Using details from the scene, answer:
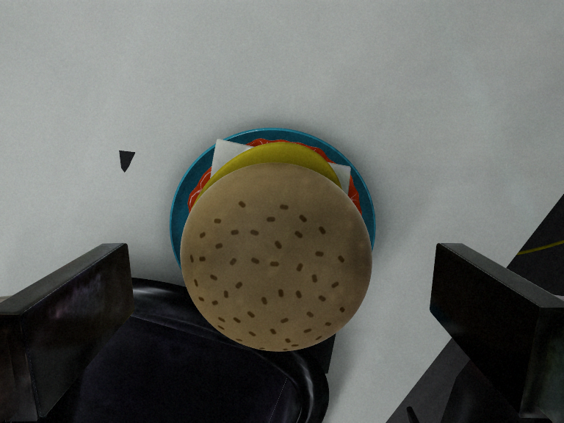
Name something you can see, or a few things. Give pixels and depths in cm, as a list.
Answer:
- toy burger (291,291): 9.6 cm

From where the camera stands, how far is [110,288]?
80 mm

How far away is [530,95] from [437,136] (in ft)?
0.15

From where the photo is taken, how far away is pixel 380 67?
0.492 ft

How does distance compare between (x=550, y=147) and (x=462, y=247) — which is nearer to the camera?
(x=462, y=247)

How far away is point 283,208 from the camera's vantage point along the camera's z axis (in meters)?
0.10

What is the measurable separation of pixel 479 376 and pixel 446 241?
42.8 cm

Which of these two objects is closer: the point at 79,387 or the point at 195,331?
the point at 195,331

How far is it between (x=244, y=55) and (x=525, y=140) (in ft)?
0.47

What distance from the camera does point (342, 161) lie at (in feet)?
0.49

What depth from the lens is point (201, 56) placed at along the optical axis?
5.81 inches

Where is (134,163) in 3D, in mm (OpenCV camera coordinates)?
(-73, -24, 157)

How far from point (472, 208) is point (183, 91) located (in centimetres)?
15.5

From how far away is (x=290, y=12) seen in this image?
144 millimetres

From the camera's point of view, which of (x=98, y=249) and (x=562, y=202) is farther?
(x=562, y=202)

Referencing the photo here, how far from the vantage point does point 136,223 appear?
0.16m

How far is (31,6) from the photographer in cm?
14.2

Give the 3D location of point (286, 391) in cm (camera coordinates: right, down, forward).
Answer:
(0.3, 10.0, 17.9)
